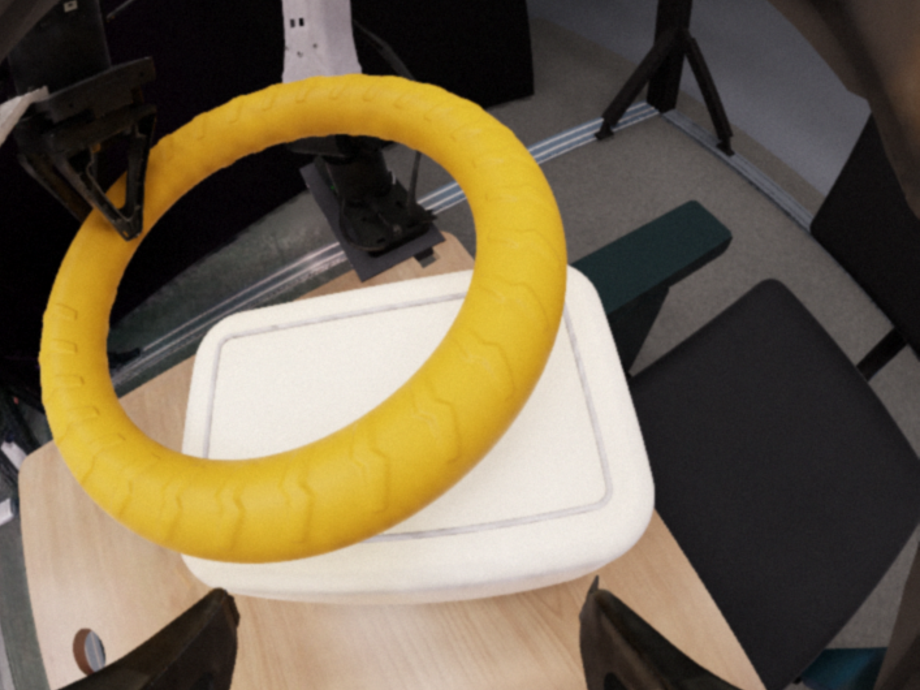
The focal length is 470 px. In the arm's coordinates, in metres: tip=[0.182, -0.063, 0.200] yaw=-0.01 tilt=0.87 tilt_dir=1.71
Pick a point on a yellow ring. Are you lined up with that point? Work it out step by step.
Yellow ring: at (493, 326)
Spot straight below the gripper: (468, 596)
Gap right in the picture ≈ 0.021 m
Gap up in the picture ≈ 0.091 m
Picture right, in the arm's axes = (cos(yaw), sin(yaw)) = (cos(-0.01), sin(-0.01)) = (1.000, -0.010)
Picture up, in the arm's axes = (-sin(yaw), cos(yaw)) = (0.010, 1.000)
Move = gap right × picture right + gap up × picture up = 0.021 × (1.000, -0.010) + 0.091 × (0.010, 1.000) = (0.022, 0.091) m
Goal = tip + move = (0.182, -0.063) + (0.022, 0.091) = (0.204, 0.028) m
Distance to move = √(0.022² + 0.091²) = 0.094 m
Lined up (within 0.02 m)? 0.094 ≥ 0.02, so no
